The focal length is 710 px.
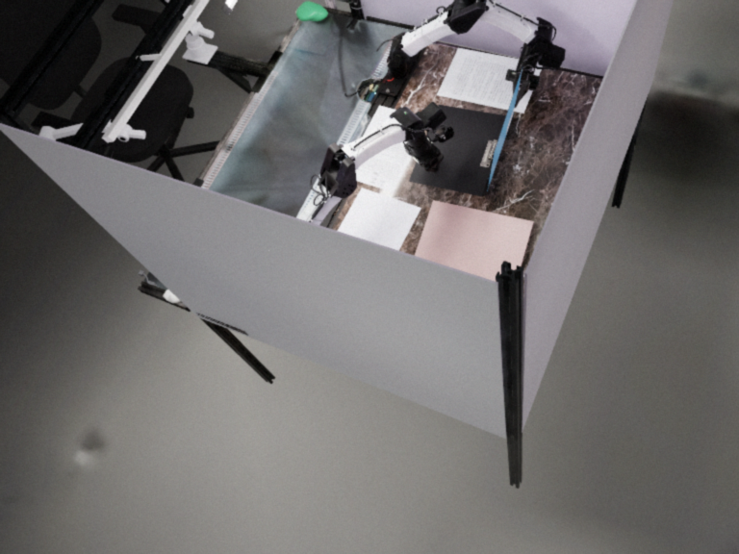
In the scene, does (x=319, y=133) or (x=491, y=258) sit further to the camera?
(x=319, y=133)

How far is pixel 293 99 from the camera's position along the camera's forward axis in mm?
2449

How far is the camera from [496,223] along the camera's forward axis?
208.0 centimetres

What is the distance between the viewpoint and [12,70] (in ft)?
8.87

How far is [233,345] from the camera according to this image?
243.8cm

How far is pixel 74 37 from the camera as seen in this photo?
1.43 metres

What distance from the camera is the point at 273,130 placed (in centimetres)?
240.6

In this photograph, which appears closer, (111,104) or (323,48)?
(111,104)

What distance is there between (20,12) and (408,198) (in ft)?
5.58

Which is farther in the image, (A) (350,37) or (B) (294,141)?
(A) (350,37)

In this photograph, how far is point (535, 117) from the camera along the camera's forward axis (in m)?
2.24

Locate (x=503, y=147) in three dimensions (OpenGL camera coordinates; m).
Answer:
(0.420, 0.405, -2.211)

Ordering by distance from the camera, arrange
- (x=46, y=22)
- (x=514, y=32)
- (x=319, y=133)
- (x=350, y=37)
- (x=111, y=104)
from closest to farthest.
(x=111, y=104) < (x=514, y=32) < (x=319, y=133) < (x=350, y=37) < (x=46, y=22)

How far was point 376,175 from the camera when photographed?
225.0cm

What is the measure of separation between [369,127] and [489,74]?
433mm

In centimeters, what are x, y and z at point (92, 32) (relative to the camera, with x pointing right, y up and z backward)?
(-115.9, 102.6, -296.2)

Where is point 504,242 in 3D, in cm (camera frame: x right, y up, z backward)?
(39.2, 9.9, -205.1)

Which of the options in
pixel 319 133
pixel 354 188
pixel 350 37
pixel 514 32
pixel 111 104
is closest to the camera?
pixel 111 104

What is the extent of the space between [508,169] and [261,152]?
821 millimetres

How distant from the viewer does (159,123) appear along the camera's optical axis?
2901 millimetres

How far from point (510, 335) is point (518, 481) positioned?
4.419ft

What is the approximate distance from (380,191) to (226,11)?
72.5 cm

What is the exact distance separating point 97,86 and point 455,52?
5.279ft
